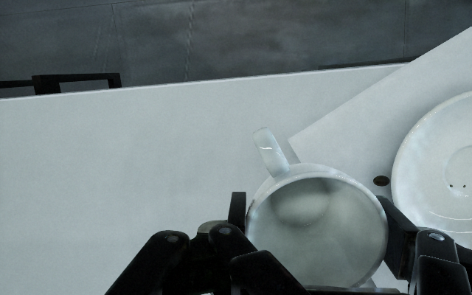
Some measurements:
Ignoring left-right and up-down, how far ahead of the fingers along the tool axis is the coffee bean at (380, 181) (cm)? 6.8 centimeters.
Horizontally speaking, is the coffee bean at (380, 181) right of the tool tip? Yes.
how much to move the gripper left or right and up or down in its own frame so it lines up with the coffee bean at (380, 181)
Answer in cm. Right: 6.8 centimeters and down: 1.1 centimeters.
